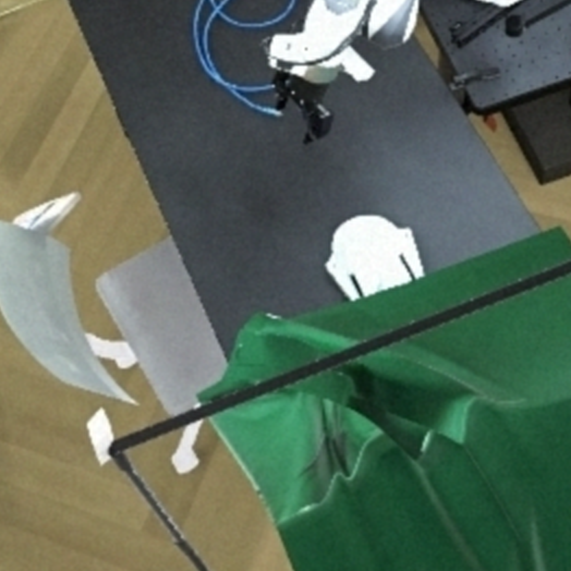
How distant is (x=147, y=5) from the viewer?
2.577 meters

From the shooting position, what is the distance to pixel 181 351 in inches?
97.87

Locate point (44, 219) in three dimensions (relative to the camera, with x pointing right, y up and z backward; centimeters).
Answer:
(-53.9, 14.9, -240.8)

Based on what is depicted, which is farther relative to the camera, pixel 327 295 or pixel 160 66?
pixel 160 66

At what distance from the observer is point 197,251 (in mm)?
2250

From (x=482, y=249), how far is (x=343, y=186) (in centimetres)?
32.6

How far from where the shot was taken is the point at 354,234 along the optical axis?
2206 mm

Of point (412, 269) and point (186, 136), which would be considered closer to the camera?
point (412, 269)

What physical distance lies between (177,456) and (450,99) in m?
1.138

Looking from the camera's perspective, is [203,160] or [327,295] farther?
[203,160]

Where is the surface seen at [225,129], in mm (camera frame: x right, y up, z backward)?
(-133, 346, -2386)

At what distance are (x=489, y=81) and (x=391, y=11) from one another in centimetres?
53.6

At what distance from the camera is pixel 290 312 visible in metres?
2.163

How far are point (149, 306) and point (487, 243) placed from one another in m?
0.828

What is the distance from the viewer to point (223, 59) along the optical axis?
2477 mm

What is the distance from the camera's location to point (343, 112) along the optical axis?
7.788 feet

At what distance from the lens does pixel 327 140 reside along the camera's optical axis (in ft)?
7.689
